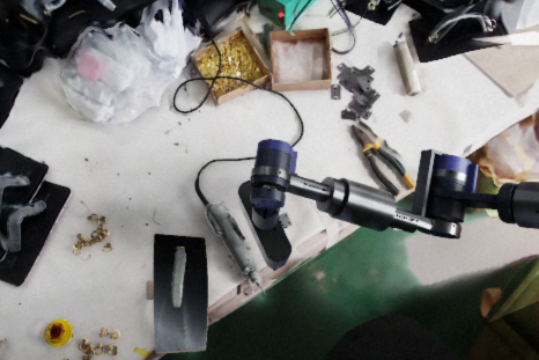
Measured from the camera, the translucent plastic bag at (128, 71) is 4.8 feet away.
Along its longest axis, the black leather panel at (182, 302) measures 0.8 feet.
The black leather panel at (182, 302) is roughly 0.4 feet across.
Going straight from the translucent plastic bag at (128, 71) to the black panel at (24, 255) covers 1.5 feet.
